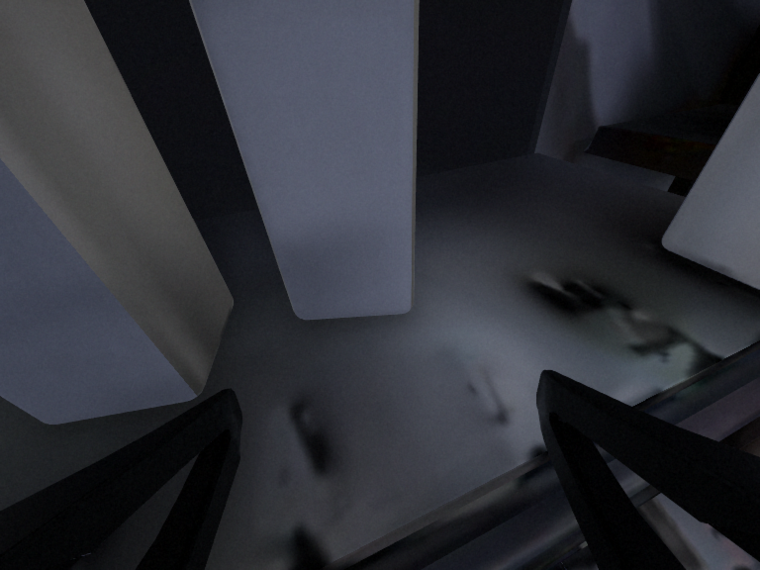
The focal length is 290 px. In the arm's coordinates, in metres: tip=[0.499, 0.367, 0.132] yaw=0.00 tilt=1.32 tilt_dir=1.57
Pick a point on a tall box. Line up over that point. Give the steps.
Tall box: at (349, 80)
Going straight down, the gripper lands at: (390, 445)
Offset right in the picture ≈ -0.004 m
Offset up in the picture ≈ 0.067 m
Picture right, in the arm's axes = (cos(yaw), sin(yaw)) = (cos(0.00), sin(0.00)) = (1.000, 0.000)
Picture up, in the arm's axes = (-sin(yaw), cos(yaw)) = (0.000, 1.000)
Move = offset right × picture right + offset up × picture up = -0.004 × (1.000, 0.000) + 0.067 × (0.000, 1.000) = (-0.004, 0.067) m
Goal = tip + move = (0.499, 0.367) + (-0.004, 0.067) = (0.495, 0.434) m
Distance to move = √((-0.004)² + 0.067²) = 0.067 m
Lined up to begin with (within 0.02 m)? 0.067 ≥ 0.02, so no
